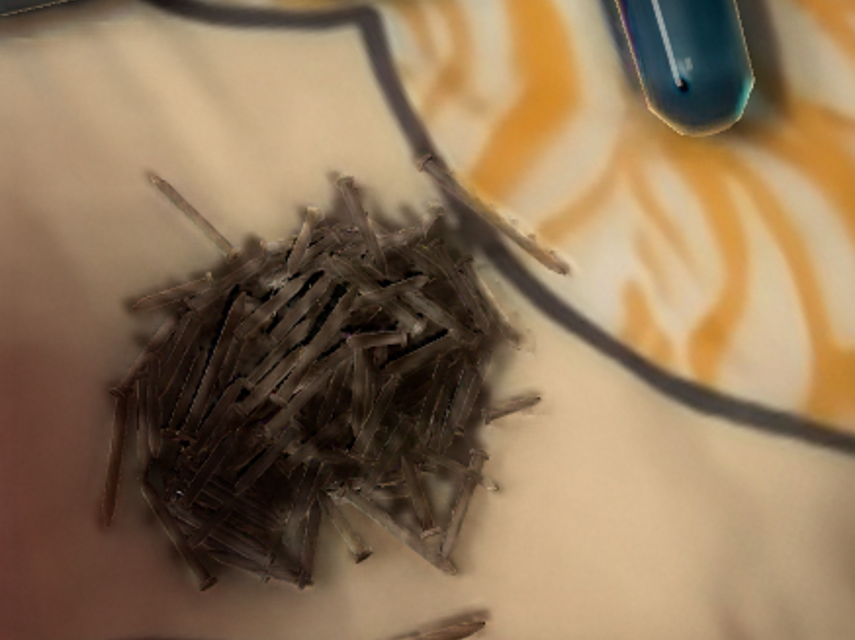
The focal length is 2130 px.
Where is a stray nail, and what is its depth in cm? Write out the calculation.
Pixel: (513, 233)
Opposite edges: (420, 160), (559, 273)
Apparent size = √((559 - 420)² + (273 - 160)²) = 179 px
Physical size ≈ 3.1 cm
Depth = focal length · physical size / apparent size = 2130 · 3.1 / 179 = 36.9 cm
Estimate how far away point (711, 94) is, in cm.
35.2
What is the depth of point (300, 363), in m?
0.341
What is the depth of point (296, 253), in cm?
35.3
